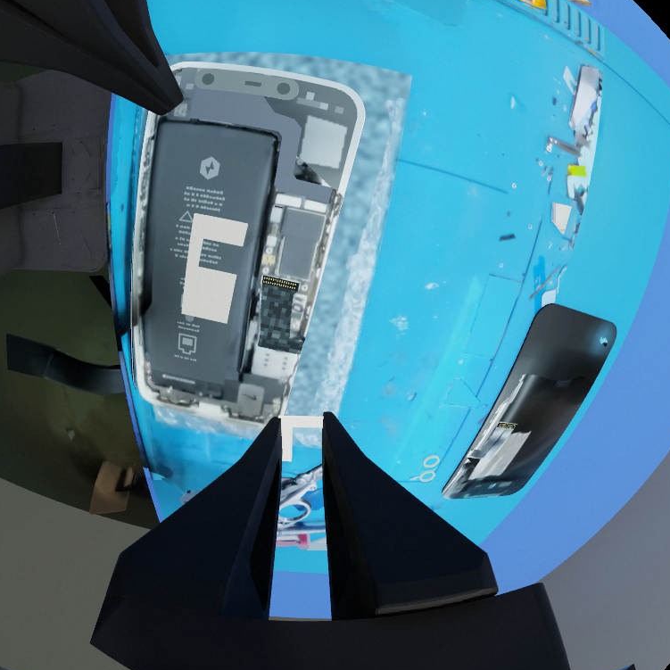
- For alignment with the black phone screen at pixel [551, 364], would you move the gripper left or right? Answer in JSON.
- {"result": "right"}
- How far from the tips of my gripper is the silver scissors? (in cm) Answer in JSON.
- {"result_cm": 9.7}
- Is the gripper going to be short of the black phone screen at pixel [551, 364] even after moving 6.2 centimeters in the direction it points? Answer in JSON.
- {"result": false}
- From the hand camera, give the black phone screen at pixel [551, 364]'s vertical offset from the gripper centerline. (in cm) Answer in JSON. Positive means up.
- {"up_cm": 0.3}
